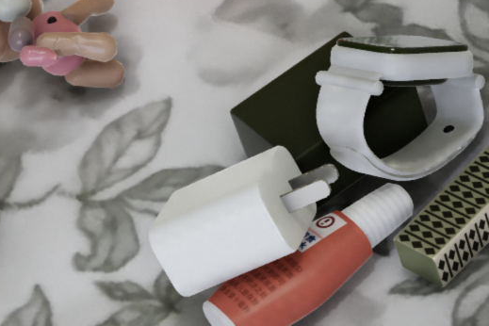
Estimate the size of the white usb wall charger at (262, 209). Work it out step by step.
Physical size ≈ 6.4 cm
Edge pixels: (156, 256), (339, 175)
Size in pixels = sqrt((339 - 156)^2 + (256 - 175)^2) = 200 px
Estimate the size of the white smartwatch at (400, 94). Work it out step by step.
Physical size ≈ 4.8 cm
Edge pixels: (400, 35), (400, 180)
Size in pixels = 180 - 35 = 145 px
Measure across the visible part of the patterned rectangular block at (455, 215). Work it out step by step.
Physical size ≈ 2.2 cm
Edge pixels: (436, 196), (485, 245)
Size in pixels = sqrt((485 - 436)^2 + (245 - 196)^2) = 69 px
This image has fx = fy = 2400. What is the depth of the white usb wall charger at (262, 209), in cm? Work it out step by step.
Distance = focal length * physical size / size in pixels = 2400 * 6.4 / 200 = 76.8 cm
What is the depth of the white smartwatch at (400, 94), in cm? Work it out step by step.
Distance = focal length * physical size / size in pixels = 2400 * 4.8 / 145 = 79.4 cm
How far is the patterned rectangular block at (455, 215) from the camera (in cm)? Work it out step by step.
Distance = focal length * physical size / size in pixels = 2400 * 2.2 / 69 = 76.5 cm
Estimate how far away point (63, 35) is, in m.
0.866
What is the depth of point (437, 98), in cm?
81.7
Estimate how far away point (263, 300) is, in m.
0.764
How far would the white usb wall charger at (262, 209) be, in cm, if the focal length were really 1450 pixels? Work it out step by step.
Distance = focal length * physical size / size in pixels = 1450 * 6.4 / 200 = 46.4 cm
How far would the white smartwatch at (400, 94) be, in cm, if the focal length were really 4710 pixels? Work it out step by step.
Distance = focal length * physical size / size in pixels = 4710 * 4.8 / 145 = 155.9 cm
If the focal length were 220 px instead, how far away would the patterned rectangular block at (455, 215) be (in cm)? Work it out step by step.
Distance = focal length * physical size / size in pixels = 220 * 2.2 / 69 = 7.0 cm
